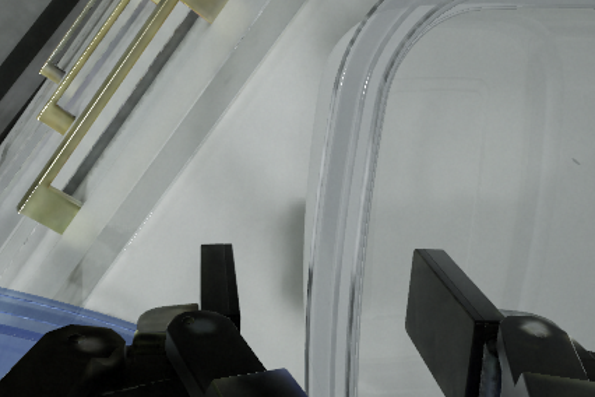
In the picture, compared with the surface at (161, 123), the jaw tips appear lower.
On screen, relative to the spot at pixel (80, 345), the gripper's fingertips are higher.
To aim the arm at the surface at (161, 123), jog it 1.6 inches left and 0.5 inches up.
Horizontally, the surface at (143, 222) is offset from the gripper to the left.
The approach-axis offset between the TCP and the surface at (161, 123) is 5.3 inches.
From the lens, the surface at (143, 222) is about 8.4 inches away.
